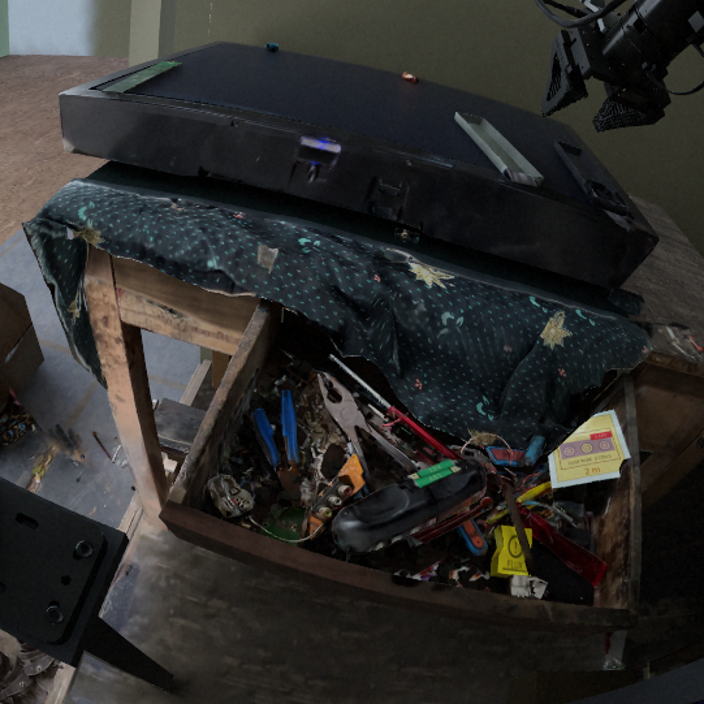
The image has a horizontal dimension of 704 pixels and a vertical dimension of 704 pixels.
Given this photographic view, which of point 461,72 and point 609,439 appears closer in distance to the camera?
point 609,439

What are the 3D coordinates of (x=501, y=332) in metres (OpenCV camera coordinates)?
(0.158, -0.019, 0.485)

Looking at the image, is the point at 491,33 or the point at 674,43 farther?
the point at 491,33

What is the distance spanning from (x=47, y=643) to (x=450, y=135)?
0.592 metres

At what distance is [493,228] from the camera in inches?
18.96

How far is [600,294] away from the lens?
1.756 ft

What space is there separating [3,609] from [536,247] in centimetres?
54.9

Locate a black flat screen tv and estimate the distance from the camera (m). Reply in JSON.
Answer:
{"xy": [352, 116], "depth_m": 0.498}

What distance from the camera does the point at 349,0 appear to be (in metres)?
0.764

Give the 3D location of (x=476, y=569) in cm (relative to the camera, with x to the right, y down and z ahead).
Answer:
(13.2, 23.2, 45.8)

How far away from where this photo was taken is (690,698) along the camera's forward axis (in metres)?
0.296

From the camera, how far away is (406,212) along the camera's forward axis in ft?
1.647

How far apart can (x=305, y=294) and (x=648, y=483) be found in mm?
663

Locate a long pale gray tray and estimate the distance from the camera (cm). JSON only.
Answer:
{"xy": [486, 137], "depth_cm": 54.1}

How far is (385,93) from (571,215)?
34.6 centimetres

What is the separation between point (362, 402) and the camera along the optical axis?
0.559 meters

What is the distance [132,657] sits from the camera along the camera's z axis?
0.522 meters

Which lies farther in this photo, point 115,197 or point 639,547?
point 115,197

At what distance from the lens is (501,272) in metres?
0.520
